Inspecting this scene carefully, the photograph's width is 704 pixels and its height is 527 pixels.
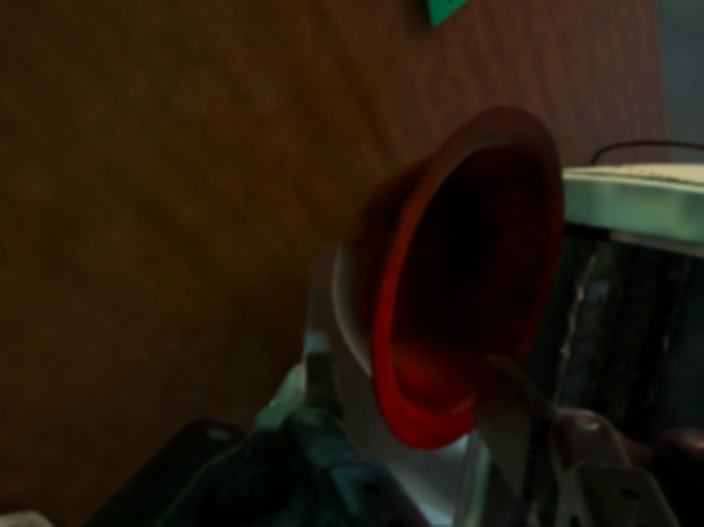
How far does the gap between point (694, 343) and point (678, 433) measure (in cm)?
47.6

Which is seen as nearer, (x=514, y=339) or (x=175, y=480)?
(x=175, y=480)

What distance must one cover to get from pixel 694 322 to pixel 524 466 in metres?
0.47

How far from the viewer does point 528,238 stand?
1.002 ft

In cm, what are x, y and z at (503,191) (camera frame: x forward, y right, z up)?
(29.5, 7.0, 3.2)

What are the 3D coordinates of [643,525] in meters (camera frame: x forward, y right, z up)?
(0.088, 0.041, -0.037)

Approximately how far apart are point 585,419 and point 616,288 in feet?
1.48

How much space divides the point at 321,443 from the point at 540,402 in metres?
0.06

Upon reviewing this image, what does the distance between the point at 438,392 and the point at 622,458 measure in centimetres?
17.6

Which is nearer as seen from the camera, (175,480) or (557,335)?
(175,480)

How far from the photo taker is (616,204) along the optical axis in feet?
1.10

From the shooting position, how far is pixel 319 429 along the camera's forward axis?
11.5 cm

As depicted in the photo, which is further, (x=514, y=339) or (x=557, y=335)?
(x=557, y=335)

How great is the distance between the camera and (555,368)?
0.48 meters

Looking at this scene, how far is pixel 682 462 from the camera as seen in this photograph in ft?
0.38

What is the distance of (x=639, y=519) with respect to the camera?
8.9 cm

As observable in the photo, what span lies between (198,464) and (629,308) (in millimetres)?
524

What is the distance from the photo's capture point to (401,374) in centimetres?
28.7

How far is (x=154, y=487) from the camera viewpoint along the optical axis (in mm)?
93

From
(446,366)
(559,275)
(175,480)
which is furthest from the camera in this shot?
(559,275)

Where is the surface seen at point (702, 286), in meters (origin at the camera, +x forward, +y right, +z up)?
(0.534, 0.287, -0.021)

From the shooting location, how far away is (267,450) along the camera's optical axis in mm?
117

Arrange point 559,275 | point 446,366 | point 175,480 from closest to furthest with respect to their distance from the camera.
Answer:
point 175,480 < point 446,366 < point 559,275
